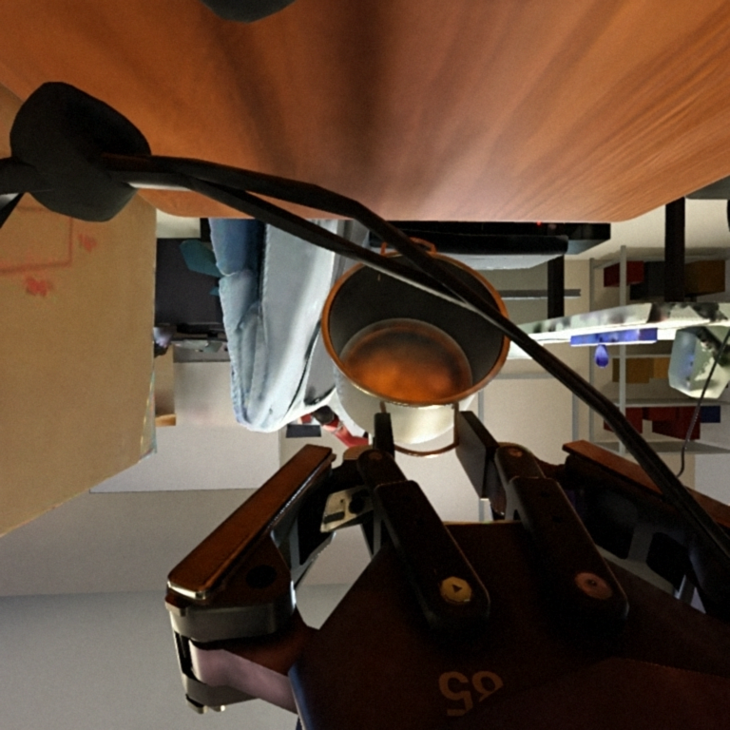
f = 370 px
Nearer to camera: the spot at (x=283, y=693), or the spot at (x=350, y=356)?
the spot at (x=283, y=693)
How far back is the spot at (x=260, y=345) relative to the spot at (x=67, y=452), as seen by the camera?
40 centimeters
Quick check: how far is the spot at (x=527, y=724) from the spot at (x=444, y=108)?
18 centimeters
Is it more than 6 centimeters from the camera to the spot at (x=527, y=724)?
no
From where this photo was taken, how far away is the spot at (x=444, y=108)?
15 centimeters
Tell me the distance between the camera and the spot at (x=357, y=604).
7 centimeters
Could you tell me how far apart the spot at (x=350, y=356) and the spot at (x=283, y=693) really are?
20 centimeters
